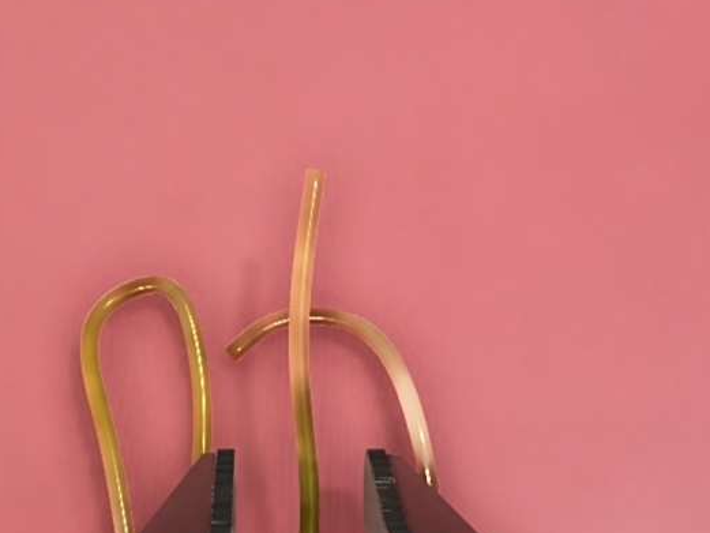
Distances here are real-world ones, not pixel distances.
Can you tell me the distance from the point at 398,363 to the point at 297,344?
0.051ft

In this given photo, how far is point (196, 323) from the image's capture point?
0.14m

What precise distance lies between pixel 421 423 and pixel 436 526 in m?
0.03

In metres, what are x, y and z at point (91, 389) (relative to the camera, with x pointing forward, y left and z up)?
(0.136, 0.025, -0.012)

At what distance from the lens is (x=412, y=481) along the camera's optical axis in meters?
0.12

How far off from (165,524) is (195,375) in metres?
0.03

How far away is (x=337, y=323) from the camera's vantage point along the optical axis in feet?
0.47

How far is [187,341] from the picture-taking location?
0.463 ft

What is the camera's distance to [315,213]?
130 millimetres

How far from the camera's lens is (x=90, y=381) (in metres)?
0.14

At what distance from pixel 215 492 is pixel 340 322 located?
0.03m

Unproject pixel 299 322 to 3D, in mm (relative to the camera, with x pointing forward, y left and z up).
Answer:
(128, 5, -5)

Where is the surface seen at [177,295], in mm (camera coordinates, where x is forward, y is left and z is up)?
(142, 18, -3)

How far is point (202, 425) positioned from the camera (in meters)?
0.14

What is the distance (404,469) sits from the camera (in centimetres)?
12.6

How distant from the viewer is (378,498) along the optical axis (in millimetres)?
118

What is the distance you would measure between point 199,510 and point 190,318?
31 millimetres
